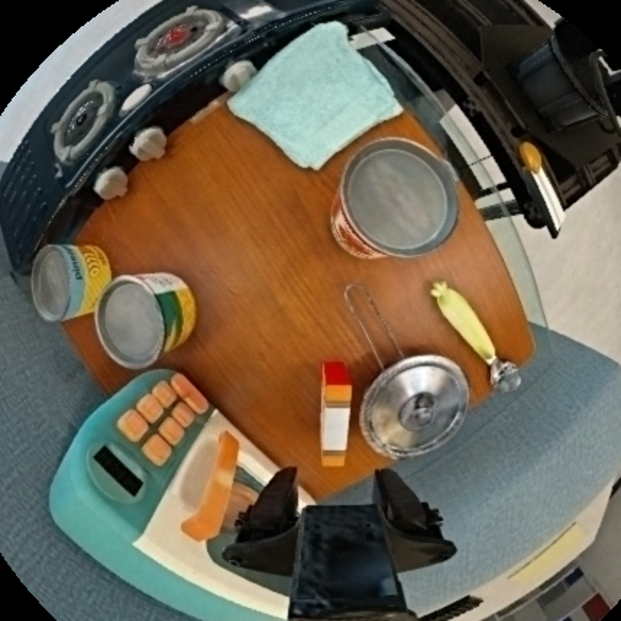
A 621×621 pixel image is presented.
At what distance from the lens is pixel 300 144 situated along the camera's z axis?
0.188 meters

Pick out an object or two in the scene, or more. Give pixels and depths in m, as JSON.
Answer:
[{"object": "tomato sauce can", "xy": [375, 203], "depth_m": 0.131}, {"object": "silver cookware", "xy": [413, 388], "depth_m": 0.195}, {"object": "light aqua folded cloth", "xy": [311, 86], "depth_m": 0.175}]

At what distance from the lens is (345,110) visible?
0.181 metres

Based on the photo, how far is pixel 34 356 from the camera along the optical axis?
17.1 centimetres

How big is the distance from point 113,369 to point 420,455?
312 millimetres

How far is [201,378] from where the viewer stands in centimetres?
22.6

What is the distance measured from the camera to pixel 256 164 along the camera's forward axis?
0.198 metres

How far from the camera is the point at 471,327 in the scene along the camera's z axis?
0.647 ft

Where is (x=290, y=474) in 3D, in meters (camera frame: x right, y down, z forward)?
(-0.013, 0.092, 0.134)

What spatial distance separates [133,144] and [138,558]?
28.9cm

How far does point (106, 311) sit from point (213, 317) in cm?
9.0

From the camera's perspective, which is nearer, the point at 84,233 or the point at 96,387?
the point at 84,233

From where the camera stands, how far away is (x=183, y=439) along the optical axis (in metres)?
0.164

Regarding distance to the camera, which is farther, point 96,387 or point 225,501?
point 96,387

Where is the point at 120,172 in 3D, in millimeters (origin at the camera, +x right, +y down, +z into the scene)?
(-165, -122, 177)

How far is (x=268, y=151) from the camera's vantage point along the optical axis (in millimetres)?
196

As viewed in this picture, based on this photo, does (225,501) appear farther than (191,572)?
Yes

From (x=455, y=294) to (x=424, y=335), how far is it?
4.5 cm
